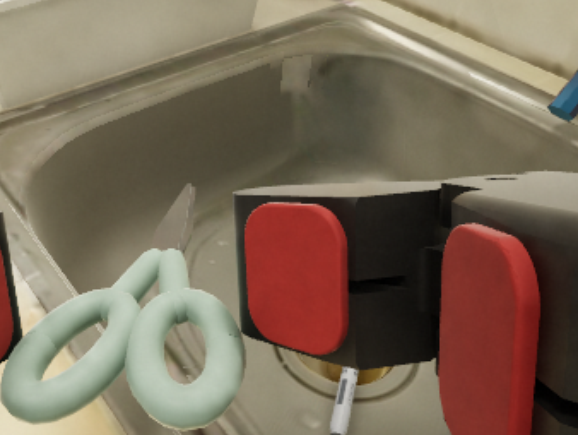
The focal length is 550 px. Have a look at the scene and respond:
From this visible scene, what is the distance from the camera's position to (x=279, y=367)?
422mm

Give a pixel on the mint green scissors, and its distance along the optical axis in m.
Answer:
(41, 401), 0.116 m

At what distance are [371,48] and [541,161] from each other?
0.551 feet

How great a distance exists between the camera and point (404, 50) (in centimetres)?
52.3

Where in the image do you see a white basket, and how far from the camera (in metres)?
[165, 9], 0.447 metres

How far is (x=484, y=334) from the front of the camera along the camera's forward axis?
0.078 m

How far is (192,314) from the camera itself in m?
0.157

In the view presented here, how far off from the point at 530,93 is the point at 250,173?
0.235 meters

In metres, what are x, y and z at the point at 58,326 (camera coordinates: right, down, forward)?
(-0.064, 0.030, 0.144)

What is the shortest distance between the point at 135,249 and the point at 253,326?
1.171 ft

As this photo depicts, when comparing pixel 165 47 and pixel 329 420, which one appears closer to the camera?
pixel 329 420

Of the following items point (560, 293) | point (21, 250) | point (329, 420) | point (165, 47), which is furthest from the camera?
point (165, 47)

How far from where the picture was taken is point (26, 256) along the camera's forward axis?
0.933ft

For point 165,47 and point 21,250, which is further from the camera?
point 165,47

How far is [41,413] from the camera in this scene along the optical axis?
116 millimetres

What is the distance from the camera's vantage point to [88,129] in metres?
0.403

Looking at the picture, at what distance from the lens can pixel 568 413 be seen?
67 millimetres

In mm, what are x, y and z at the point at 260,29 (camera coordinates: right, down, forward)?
(-30, -164, 525)

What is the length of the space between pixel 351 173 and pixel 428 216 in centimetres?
45.7
